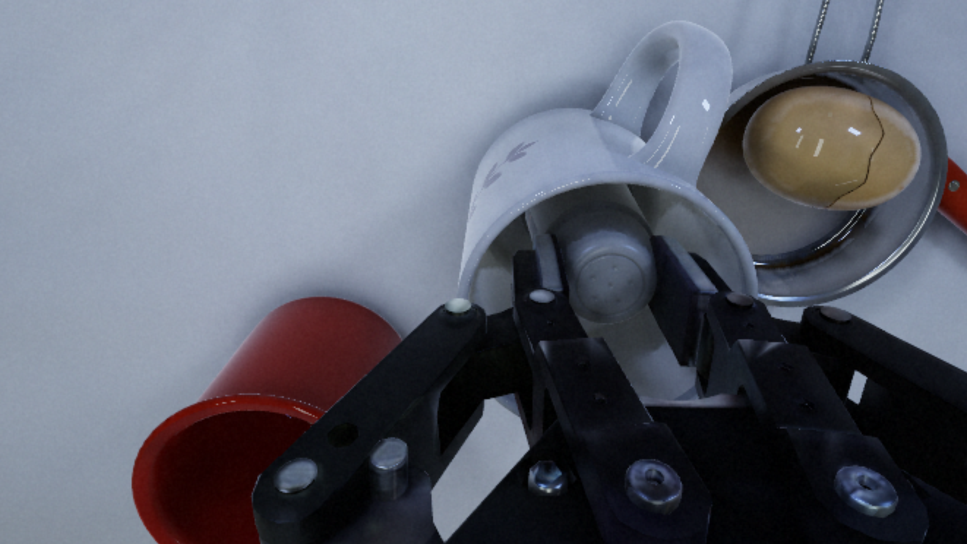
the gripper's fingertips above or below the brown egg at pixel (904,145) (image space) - below
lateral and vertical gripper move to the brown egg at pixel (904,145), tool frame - 10.8 cm right / 3.0 cm up
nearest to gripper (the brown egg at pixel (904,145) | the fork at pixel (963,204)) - the brown egg
